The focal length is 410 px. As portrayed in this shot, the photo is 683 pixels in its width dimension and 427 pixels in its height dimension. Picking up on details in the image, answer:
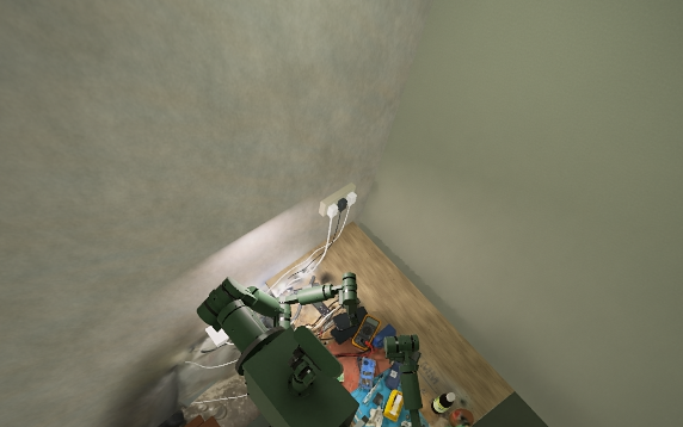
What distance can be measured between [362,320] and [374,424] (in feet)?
1.420

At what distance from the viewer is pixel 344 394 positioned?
1.117 metres

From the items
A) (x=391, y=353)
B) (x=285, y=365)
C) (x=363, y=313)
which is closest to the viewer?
(x=285, y=365)

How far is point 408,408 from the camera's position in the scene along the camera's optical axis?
1348mm

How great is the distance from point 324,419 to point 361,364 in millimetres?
717

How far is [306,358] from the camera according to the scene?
46.02 inches

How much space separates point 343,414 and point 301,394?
123mm

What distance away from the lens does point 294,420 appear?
1061 millimetres

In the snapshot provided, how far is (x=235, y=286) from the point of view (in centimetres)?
134.4

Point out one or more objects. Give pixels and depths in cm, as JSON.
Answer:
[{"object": "blue mat", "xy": [361, 395], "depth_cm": 168.3}, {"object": "yellow tape dispenser", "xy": [397, 402], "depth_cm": 162.9}, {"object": "yellow digital multimeter", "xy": [371, 326], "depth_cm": 181.6}]

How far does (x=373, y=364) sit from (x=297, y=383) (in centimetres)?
77.2

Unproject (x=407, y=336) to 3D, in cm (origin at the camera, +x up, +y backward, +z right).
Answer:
(-43.8, -144.0, 23.4)

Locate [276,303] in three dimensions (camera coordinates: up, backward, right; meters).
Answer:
(-0.343, -1.529, -0.246)

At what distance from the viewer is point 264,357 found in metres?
1.158

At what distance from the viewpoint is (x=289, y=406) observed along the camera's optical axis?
3.550 feet

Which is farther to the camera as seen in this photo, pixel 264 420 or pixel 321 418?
pixel 264 420

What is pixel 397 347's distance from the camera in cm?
141.8

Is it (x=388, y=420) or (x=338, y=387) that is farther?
(x=388, y=420)
